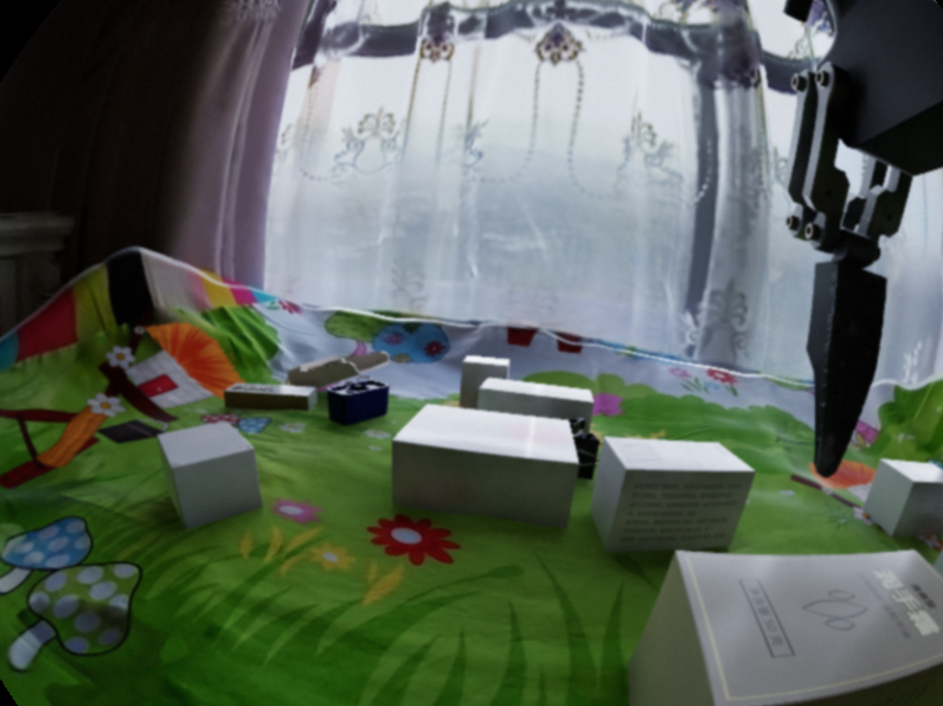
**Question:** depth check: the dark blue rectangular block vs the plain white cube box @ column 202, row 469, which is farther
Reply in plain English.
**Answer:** Between the plain white cube box @ column 202, row 469 and the dark blue rectangular block, the one that lies farther from the camera is the dark blue rectangular block.

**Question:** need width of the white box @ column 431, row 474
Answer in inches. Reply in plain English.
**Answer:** The white box @ column 431, row 474 is approximately 3.3 in in width.

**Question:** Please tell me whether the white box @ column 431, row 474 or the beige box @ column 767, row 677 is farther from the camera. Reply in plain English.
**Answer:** When the white box @ column 431, row 474 and the beige box @ column 767, row 677 are compared by camera distance, the farther is the white box.

